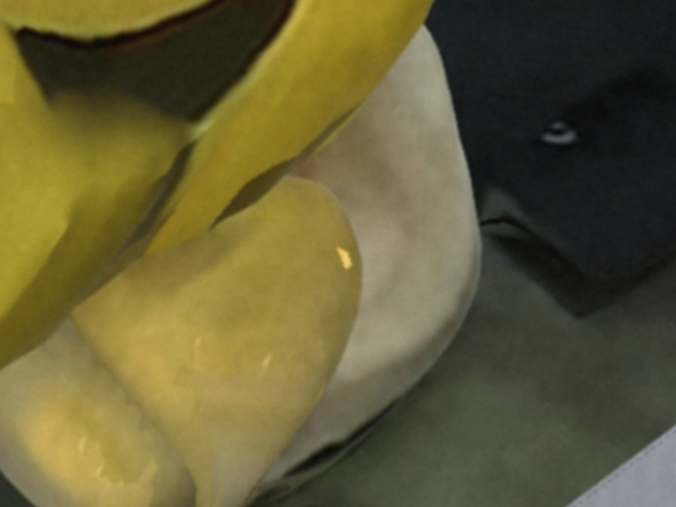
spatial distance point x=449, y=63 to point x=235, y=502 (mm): 424
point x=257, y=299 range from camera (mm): 701
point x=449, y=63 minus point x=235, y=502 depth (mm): 304
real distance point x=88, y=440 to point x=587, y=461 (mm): 291
